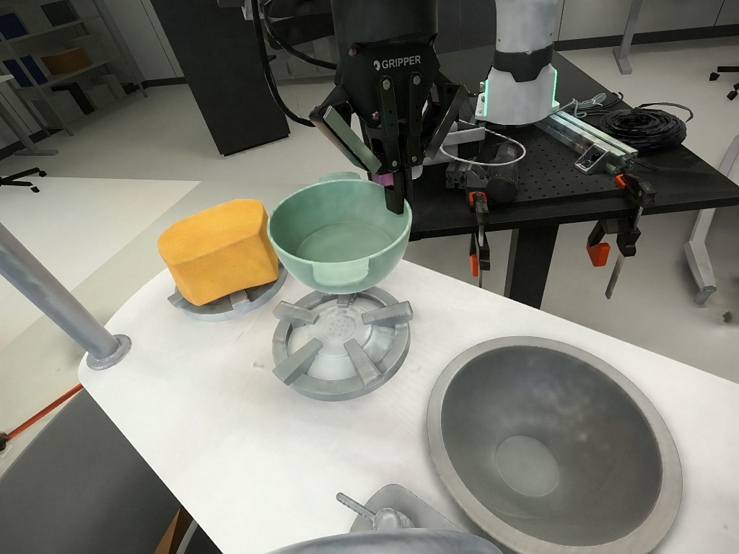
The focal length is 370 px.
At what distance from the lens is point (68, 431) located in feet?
1.555

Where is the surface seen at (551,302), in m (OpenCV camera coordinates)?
(0.711, 0.100, 1.458)

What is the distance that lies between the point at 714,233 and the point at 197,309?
6.711ft

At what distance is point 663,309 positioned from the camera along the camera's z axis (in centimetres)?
135.3

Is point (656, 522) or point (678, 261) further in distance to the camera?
point (678, 261)

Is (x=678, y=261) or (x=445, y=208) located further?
(x=678, y=261)

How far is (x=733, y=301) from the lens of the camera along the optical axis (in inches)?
52.45

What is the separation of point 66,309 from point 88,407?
243 millimetres

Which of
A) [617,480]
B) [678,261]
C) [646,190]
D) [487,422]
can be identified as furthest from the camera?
[678,261]

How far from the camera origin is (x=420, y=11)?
0.232 m

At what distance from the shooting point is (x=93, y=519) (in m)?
0.458

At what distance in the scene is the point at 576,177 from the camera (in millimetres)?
721

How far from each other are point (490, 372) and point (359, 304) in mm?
138

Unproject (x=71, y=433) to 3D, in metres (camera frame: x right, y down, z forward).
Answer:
(-0.381, 0.200, 0.475)

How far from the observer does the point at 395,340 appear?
33.5 centimetres

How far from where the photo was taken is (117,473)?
49.4 cm

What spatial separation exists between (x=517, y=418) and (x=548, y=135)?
0.751 metres

